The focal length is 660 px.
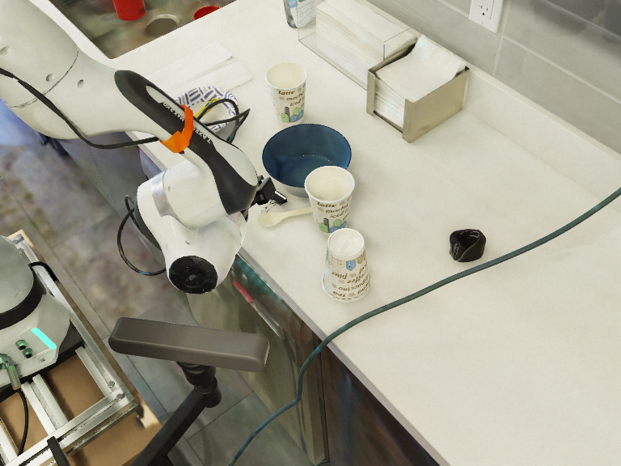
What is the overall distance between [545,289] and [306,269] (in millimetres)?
419

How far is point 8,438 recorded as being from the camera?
1.123m

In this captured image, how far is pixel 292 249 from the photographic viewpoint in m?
1.232

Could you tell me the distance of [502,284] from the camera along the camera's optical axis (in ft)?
3.807

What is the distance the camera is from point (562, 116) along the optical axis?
1.256 m

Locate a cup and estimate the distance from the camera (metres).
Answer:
(324, 182), 1.226 metres

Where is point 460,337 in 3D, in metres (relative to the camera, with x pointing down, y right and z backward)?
(0.174, 0.249, -1.099)

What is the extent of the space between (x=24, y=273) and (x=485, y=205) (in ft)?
2.747

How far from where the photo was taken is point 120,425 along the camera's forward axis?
1.165 metres

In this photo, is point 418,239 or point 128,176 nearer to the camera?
point 418,239

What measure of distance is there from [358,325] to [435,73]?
578mm

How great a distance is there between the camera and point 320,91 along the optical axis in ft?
4.959

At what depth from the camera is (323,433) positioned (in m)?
1.611

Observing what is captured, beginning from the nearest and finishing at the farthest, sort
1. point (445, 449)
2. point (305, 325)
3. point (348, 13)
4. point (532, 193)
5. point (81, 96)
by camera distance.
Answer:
point (81, 96)
point (445, 449)
point (305, 325)
point (532, 193)
point (348, 13)

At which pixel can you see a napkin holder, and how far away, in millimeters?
(432, 104), 1349 millimeters

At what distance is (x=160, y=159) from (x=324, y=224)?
1.356 feet

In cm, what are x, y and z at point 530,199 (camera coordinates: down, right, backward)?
(-6.5, 42.5, -127.8)

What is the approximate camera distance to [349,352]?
43.02 inches

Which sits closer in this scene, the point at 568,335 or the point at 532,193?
the point at 568,335
